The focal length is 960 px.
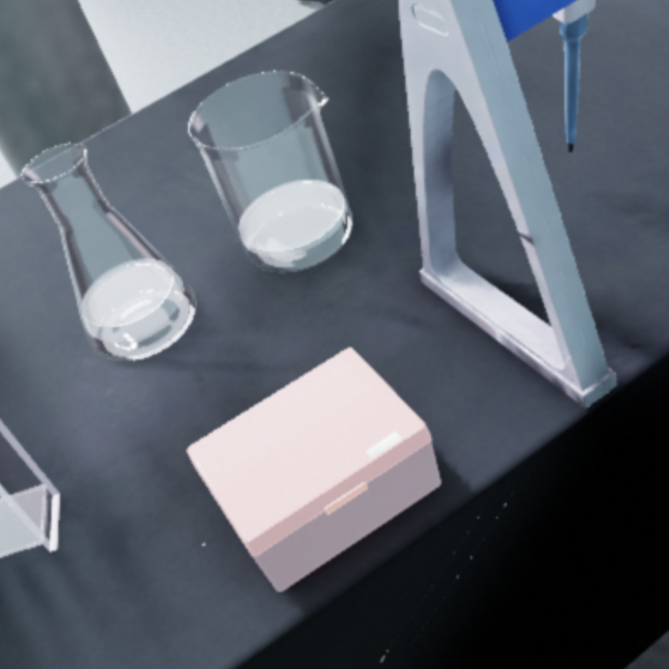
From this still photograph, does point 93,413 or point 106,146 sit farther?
point 106,146

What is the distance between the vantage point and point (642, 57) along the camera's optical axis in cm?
80.1

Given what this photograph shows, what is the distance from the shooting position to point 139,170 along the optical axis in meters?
0.889

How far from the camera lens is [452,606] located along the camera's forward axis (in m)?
0.592

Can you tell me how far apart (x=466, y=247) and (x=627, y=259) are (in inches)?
4.47

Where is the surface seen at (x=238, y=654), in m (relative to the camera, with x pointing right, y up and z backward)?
(-0.051, -0.171, -0.511)

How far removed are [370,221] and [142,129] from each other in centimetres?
31.1

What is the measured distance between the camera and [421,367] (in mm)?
622

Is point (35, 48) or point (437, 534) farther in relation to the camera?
point (35, 48)

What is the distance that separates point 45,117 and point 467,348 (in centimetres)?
71.0

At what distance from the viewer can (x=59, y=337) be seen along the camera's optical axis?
0.746m

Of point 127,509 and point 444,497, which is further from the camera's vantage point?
point 127,509

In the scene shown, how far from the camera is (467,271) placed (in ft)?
2.135

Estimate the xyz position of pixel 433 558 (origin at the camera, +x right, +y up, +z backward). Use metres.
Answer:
(0.057, -0.130, -0.553)

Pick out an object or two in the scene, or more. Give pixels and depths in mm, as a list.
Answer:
- pink pipette tip box (295, 519): 500 mm
- clear glass beaker (243, 158): 648 mm
- erlenmeyer flask (110, 264): 657 mm

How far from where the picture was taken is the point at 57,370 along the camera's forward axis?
719mm

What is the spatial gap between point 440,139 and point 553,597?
12.71 inches

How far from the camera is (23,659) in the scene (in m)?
0.546
